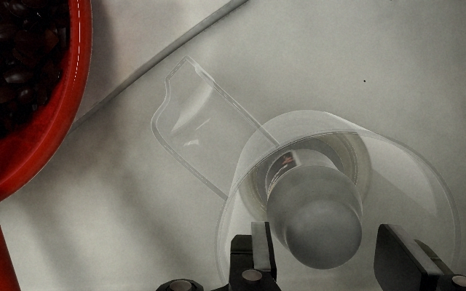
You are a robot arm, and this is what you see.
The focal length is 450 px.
- How far from the tips of my gripper is the point at column 11, row 135?
- 14.8 cm
- In the wrist view, how should the gripper be shifted to sit in line with the point at column 81, row 13?
- 8.4 cm to the left / 8.3 cm up
- Is the gripper's aim off the point at column 320, row 179 by no more than 5 cm? (yes/no)
- Yes
- What's the camera depth reading for the point at column 81, row 13?
- 15.4 cm
- what's the forward distance to the point at column 320, row 179 from the fingertips along the gripper's pointing direction
- 1.4 cm
